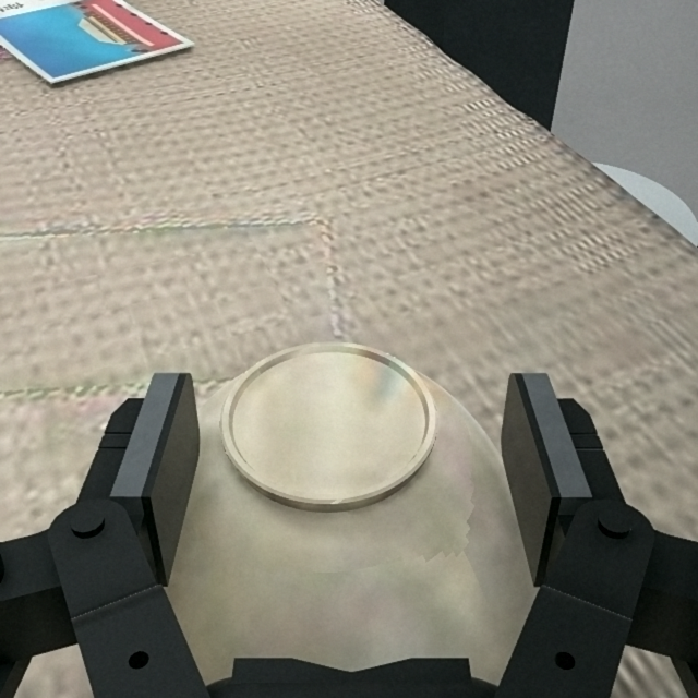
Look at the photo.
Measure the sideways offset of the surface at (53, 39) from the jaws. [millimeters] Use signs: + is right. -182
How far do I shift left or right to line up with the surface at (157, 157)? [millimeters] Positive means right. -93
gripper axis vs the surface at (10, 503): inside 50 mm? no
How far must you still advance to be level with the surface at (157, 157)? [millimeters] 244
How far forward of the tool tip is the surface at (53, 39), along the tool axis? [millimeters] 384
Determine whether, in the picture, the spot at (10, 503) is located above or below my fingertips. below
